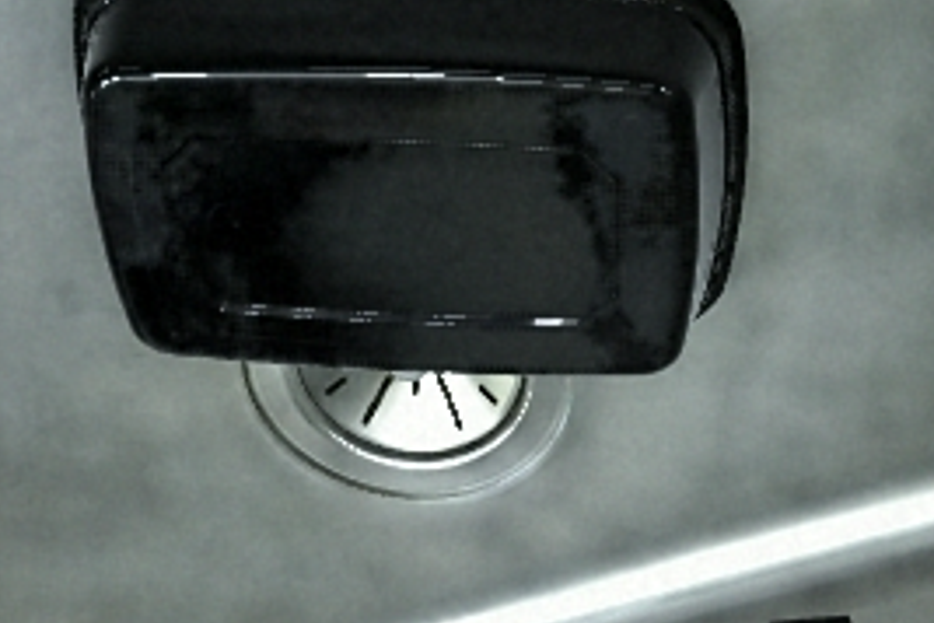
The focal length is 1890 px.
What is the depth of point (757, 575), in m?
0.706
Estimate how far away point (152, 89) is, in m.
0.551
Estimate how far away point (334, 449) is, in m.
0.707
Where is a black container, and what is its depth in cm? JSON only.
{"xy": [515, 159], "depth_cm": 56.2}
